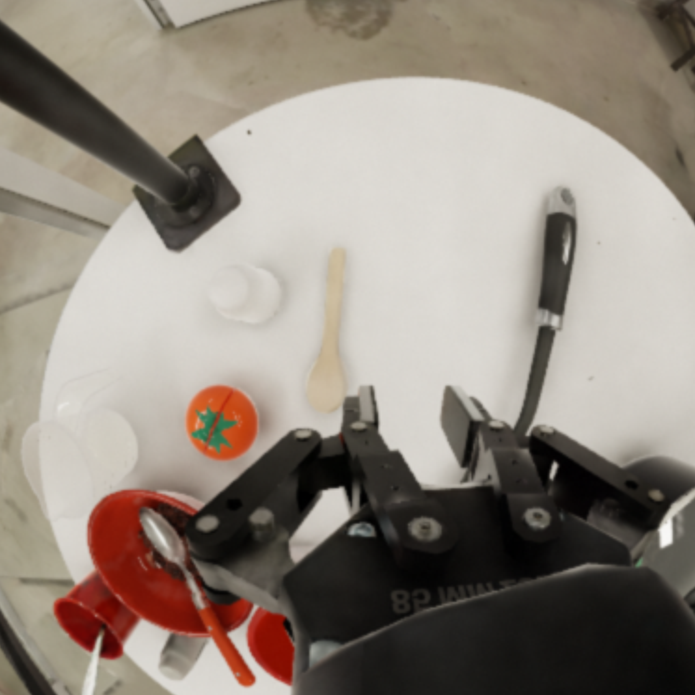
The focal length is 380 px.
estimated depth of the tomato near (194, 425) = 25.3 centimeters.
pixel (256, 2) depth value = 92.0 centimeters.
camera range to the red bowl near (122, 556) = 27.9 centimeters.
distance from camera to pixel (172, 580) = 29.9 centimeters.
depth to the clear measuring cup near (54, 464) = 25.0 centimeters.
